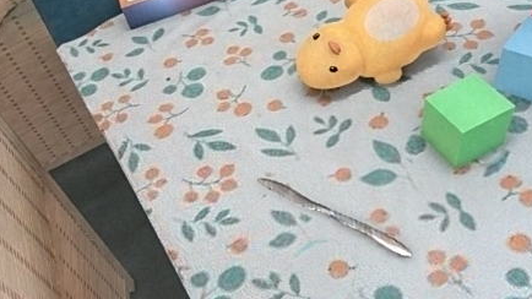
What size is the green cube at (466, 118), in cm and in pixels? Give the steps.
Physical span ≈ 9.7 cm
Edges: (449, 85), (484, 154)
Span in pixels = √((484 - 449)² + (154 - 85)²) = 77 px
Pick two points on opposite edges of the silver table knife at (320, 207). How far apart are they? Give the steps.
Physical span ≈ 22.1 cm
Edges: (259, 177), (411, 253)
Span in pixels = √((411 - 259)² + (253 - 177)²) = 170 px
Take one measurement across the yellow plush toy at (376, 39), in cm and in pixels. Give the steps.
Physical span ≈ 13.0 cm
Edges: (344, 2), (401, 67)
Span in pixels = √((401 - 344)² + (67 - 2)²) = 86 px
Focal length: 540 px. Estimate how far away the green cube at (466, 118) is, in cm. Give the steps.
Distance from the camera = focal length × physical span / span in pixels = 540 × 9.7 / 77 = 68.0 cm
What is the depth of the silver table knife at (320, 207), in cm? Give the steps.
Distance from the camera = focal length × physical span / span in pixels = 540 × 22.1 / 170 = 70.2 cm
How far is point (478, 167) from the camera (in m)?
0.671
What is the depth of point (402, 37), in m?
0.721
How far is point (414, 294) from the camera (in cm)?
59.9
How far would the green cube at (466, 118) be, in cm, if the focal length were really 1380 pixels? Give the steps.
Distance from the camera = focal length × physical span / span in pixels = 1380 × 9.7 / 77 = 173.8 cm
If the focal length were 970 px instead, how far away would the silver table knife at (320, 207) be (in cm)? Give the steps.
Distance from the camera = focal length × physical span / span in pixels = 970 × 22.1 / 170 = 126.1 cm
